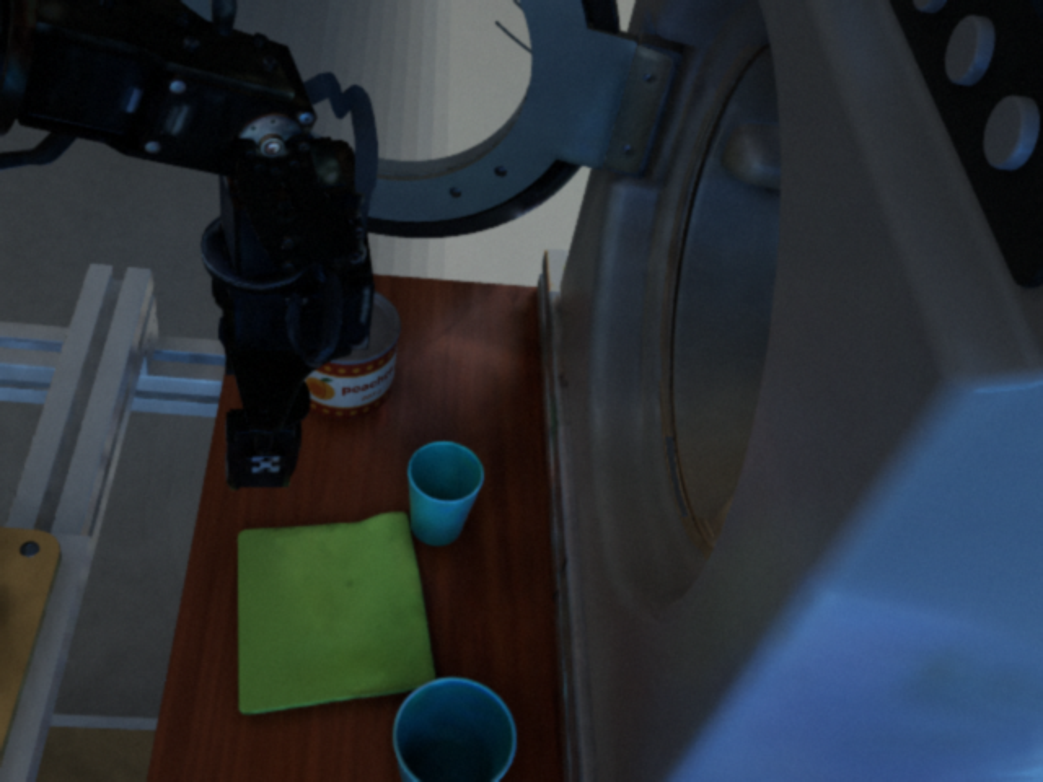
> open gripper how much for the turquoise cup?
Around 3.8 cm across.
> i wonder if the lime green folded cloth at (x=323, y=611) is wider than 19 cm
(Y/N)
N.
> The turquoise cup length?
close to 6.1 cm
